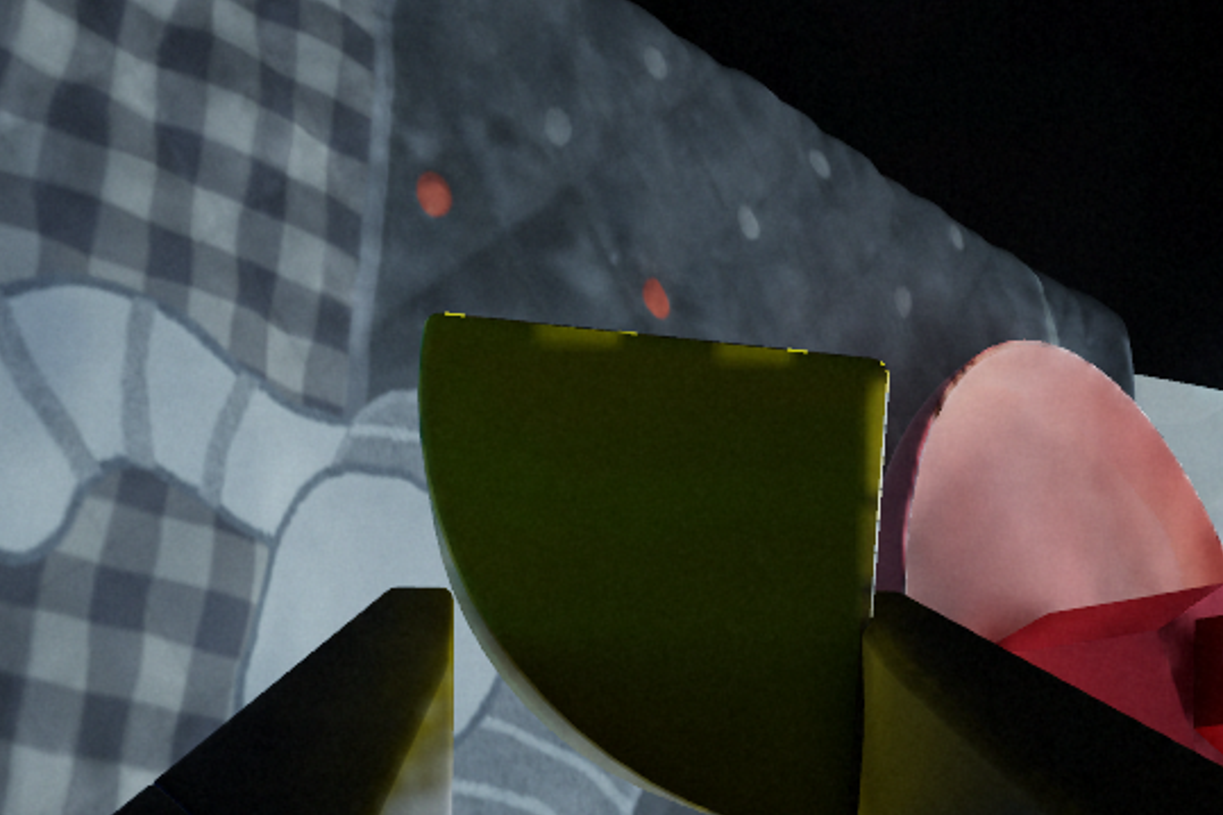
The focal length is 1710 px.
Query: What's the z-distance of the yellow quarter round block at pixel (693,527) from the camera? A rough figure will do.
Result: 0.10 m
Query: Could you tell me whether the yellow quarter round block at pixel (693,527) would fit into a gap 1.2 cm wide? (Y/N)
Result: N
